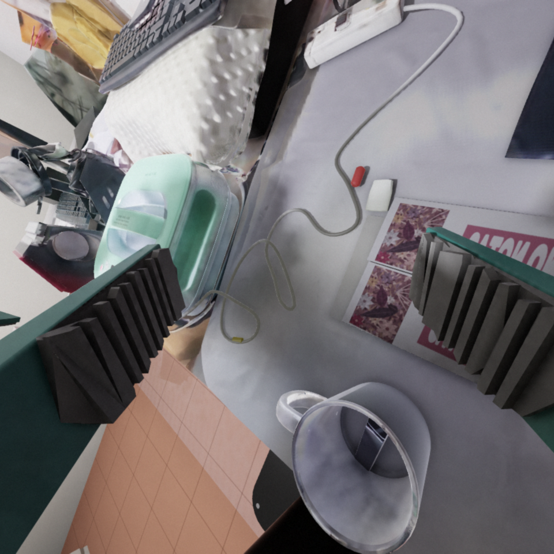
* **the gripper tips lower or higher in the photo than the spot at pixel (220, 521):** Higher.
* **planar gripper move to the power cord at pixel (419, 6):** Right by 7 inches, then up by 8 inches.
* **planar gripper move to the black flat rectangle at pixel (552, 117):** Right by 9 inches, then up by 2 inches.
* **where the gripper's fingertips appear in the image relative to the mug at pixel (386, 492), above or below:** Above.
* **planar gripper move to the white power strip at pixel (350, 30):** Right by 4 inches, then up by 7 inches.
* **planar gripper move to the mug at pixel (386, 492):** Right by 3 inches, then down by 8 inches.
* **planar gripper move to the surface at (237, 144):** Left by 3 inches, then up by 2 inches.
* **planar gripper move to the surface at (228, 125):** Left by 3 inches, then up by 3 inches.
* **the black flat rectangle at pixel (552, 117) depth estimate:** 8 inches.
